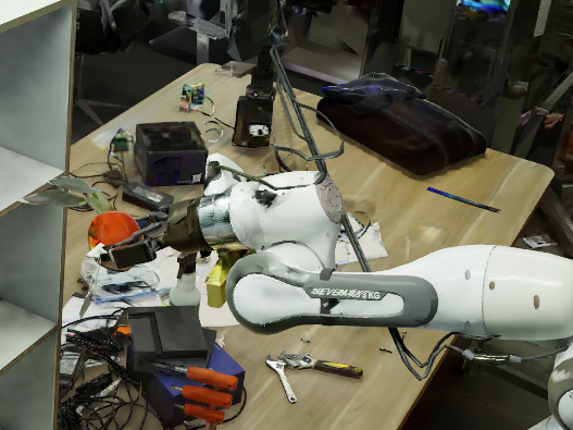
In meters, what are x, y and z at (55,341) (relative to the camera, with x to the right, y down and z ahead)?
(-0.401, 0.220, 1.906)

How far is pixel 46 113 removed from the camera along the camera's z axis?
5.598ft

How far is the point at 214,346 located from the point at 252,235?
35.51 inches

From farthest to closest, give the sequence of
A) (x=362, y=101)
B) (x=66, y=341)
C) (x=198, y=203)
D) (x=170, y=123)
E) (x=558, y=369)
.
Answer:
(x=362, y=101) → (x=170, y=123) → (x=66, y=341) → (x=198, y=203) → (x=558, y=369)

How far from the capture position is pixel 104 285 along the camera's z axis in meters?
2.501

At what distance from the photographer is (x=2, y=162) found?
1735 millimetres

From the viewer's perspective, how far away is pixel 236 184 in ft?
4.743

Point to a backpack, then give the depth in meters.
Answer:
[406,139], 3.263 meters

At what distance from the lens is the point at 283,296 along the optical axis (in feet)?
4.294

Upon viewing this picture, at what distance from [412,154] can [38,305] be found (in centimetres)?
159.4

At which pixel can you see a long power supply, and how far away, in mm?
(150, 198), 2878 mm

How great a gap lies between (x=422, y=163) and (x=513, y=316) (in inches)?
77.58

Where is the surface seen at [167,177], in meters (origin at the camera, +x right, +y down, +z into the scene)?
(-0.323, -0.101, 2.988)

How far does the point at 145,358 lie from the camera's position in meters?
2.177

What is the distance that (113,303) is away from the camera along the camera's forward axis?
248.1 cm

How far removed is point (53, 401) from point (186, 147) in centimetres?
117.7

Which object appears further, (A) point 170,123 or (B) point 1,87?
(A) point 170,123

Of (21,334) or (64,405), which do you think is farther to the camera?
(64,405)

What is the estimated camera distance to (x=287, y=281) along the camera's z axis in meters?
1.307
